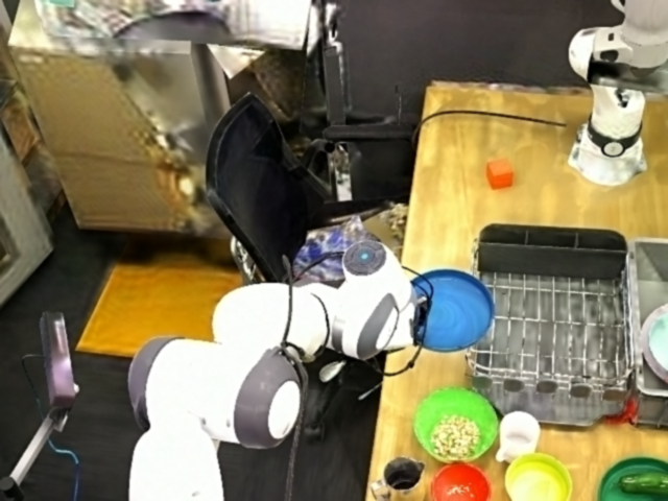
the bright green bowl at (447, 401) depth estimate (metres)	1.82
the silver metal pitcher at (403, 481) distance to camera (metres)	1.76
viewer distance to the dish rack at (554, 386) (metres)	1.74
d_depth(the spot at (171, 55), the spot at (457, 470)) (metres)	0.95
